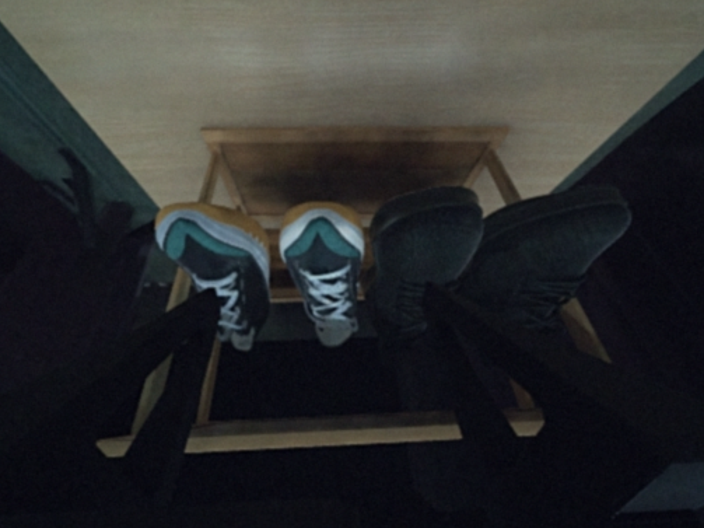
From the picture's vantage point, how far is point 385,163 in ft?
1.444

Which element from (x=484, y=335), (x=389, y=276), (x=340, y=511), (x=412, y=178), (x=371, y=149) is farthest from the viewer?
(x=412, y=178)

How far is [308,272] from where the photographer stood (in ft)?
0.829

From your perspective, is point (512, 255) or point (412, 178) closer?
point (512, 255)

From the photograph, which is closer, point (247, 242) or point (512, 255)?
point (247, 242)

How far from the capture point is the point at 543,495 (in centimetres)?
7.0

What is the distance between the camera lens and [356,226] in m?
0.219

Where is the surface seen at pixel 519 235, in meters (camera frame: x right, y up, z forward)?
(0.147, 0.031, 0.251)

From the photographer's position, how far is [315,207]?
0.203 m

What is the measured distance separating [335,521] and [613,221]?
0.271 m

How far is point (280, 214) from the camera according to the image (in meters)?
0.538

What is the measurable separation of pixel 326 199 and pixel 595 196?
38.9 cm

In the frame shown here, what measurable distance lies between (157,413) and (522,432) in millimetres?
254

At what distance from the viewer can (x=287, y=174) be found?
1.439ft

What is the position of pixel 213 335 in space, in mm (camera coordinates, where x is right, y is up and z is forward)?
(-57, -27, 106)

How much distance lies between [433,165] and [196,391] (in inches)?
18.42

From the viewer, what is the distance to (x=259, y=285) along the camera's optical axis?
0.292 m

